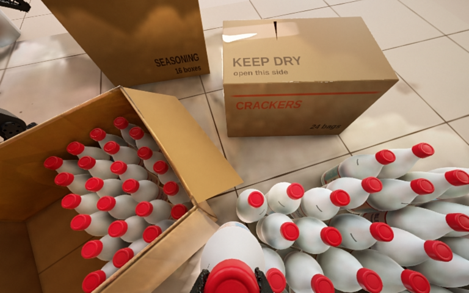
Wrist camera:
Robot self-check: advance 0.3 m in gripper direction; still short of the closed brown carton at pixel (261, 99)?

Yes

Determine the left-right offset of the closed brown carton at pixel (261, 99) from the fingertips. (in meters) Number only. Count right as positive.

+0.069

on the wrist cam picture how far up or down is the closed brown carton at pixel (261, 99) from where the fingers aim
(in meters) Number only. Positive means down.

-0.076

